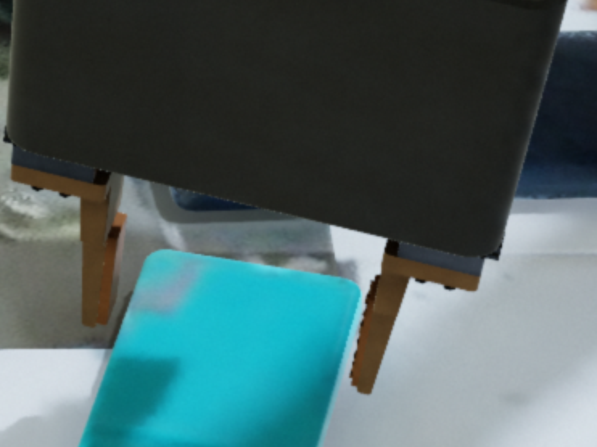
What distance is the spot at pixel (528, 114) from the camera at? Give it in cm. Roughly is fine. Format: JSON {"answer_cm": 78}
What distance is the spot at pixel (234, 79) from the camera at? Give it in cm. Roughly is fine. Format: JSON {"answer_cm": 78}
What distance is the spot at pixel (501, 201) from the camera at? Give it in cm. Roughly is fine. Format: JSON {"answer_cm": 80}
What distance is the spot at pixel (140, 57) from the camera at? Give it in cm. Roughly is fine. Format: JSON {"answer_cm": 78}
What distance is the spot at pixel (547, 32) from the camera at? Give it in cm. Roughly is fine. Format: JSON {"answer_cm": 76}
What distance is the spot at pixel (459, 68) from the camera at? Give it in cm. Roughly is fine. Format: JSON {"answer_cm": 77}
